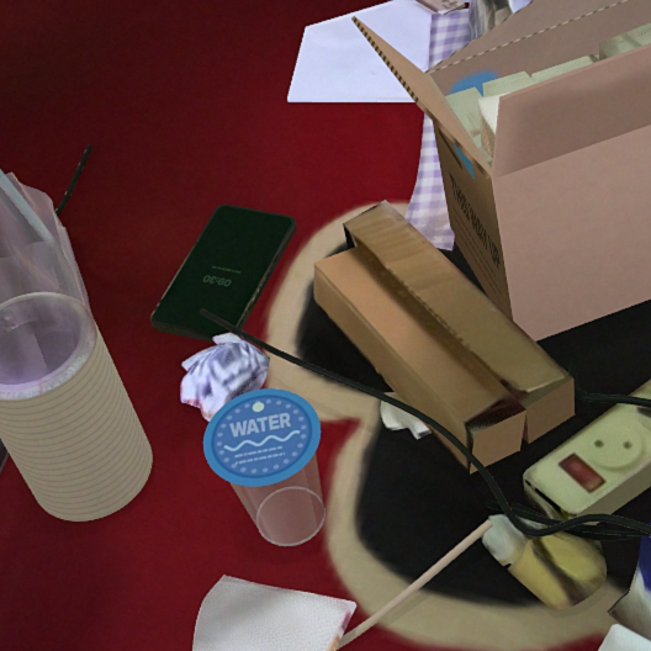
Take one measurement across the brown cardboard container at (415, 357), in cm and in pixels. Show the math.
Physical size ≈ 6.2 cm
Endpoints: (388, 385), (445, 328)
Apparent size = √((445 − 388)² + (385 − 328)²) = 81 px
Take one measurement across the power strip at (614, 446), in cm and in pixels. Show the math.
Physical size ≈ 6.0 cm
Endpoints: (595, 419), (646, 489)
Apparent size = √((646 − 595)² + (489 − 419)²) = 87 px
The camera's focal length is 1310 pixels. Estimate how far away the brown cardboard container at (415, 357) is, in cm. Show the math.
Depth = focal length × physical size / apparent size = 1310 × 6.2 / 81 = 100.3 cm
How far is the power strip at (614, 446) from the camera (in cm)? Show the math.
Depth = focal length × physical size / apparent size = 1310 × 6.0 / 87 = 90.3 cm
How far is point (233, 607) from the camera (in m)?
0.895
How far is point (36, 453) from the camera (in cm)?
90.8
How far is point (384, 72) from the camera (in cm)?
125.9
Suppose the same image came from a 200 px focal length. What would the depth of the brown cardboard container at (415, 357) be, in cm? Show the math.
Depth = focal length × physical size / apparent size = 200 × 6.2 / 81 = 15.3 cm
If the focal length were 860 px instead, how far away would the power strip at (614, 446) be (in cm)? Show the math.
Depth = focal length × physical size / apparent size = 860 × 6.0 / 87 = 59.3 cm
